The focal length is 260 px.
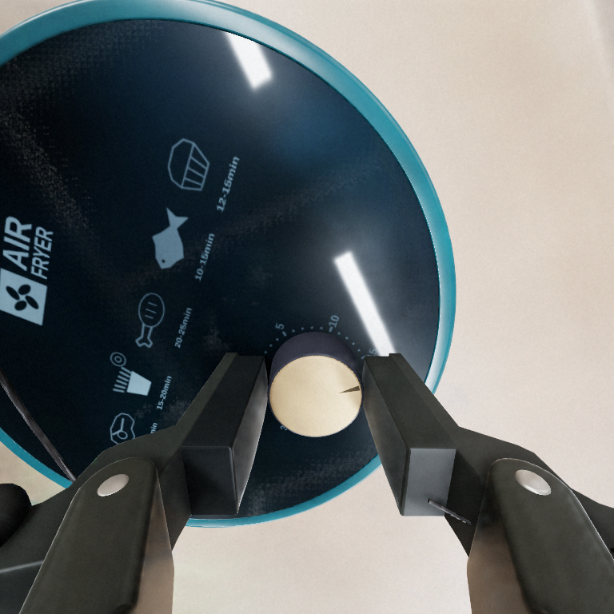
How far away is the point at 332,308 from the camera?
0.319ft

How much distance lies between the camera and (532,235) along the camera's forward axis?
1.111ft

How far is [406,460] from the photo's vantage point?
5.6cm

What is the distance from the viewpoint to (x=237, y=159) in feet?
0.275

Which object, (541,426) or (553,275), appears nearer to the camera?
(553,275)

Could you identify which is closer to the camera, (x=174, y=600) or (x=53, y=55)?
(x=53, y=55)

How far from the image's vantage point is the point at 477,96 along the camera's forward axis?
0.298 metres

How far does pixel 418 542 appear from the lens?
488 millimetres

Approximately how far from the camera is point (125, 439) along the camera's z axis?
0.114 m

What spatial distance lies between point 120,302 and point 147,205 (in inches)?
1.49

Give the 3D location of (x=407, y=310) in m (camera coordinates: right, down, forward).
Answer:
(0.038, 0.001, 0.098)

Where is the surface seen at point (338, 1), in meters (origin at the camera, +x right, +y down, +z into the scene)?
(0.034, -0.328, 0.275)

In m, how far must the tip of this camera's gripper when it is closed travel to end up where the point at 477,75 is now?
0.396

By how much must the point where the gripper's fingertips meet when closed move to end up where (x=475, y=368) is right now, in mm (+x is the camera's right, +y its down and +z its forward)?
(253, 66, 286)

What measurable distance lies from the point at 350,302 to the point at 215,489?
0.069 metres

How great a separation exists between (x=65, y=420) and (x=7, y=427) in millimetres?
27

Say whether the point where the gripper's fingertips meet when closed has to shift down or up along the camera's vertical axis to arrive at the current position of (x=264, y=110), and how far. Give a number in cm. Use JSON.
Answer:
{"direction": "up", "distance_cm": 8.9}

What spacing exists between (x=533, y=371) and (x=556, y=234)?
20.2 centimetres

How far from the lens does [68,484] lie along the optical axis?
12.0 centimetres

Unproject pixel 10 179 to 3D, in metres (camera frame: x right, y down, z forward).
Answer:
(-0.099, -0.043, 0.086)

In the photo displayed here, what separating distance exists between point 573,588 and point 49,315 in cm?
14.9

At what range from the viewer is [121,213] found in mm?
88

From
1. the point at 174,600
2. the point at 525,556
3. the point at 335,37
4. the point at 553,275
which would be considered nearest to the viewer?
the point at 525,556

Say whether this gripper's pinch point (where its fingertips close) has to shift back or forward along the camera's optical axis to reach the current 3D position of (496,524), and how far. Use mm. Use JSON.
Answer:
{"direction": "back", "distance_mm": 64}

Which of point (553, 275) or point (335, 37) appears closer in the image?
point (335, 37)

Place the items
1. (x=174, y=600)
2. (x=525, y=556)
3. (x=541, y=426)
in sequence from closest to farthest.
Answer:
(x=525, y=556) → (x=541, y=426) → (x=174, y=600)

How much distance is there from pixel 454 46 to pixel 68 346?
440 mm
